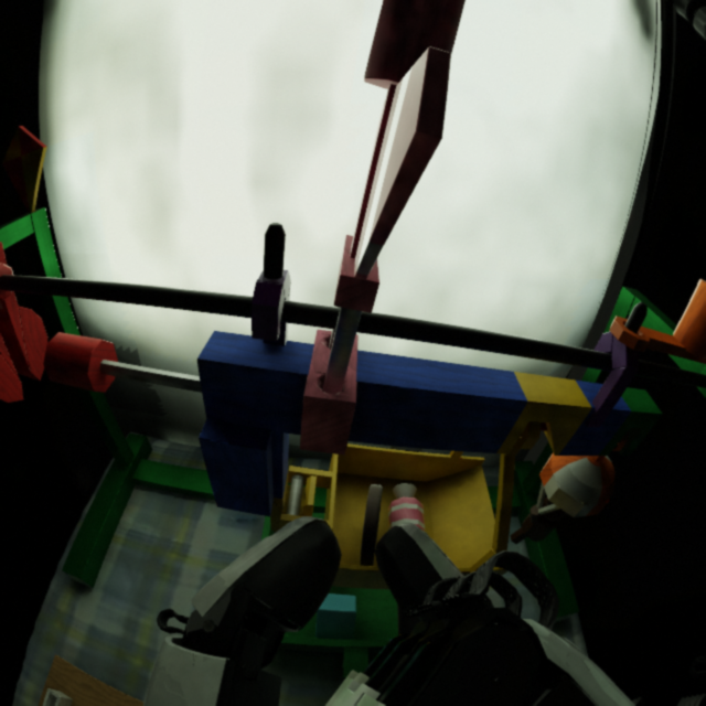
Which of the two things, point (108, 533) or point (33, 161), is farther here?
point (108, 533)

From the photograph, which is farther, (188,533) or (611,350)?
(188,533)

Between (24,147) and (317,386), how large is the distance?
0.845ft

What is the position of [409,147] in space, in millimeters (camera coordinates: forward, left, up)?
(35, -6, 23)

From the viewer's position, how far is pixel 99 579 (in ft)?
0.75

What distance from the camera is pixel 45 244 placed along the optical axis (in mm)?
184

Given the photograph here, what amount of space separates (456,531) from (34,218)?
1.126 feet

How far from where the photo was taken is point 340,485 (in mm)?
211

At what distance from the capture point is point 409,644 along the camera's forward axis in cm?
5.9

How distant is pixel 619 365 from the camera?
4.36 inches

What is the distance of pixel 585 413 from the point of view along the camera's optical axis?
0.12 metres

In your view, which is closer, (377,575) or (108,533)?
(377,575)

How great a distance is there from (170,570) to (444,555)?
28.1 cm

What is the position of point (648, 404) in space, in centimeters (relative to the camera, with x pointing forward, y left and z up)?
(13.0, -14.0, -2.4)

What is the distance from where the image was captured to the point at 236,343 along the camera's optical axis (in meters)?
0.12

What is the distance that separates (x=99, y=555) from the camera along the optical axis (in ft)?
0.79

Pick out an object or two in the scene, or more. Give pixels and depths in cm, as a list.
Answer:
- hanging ornament [585,491]: 14.6 cm
- pink paddle [423,33]: 5.7 cm
- long blue beam [478,413]: 12.3 cm

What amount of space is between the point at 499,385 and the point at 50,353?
7.23 inches
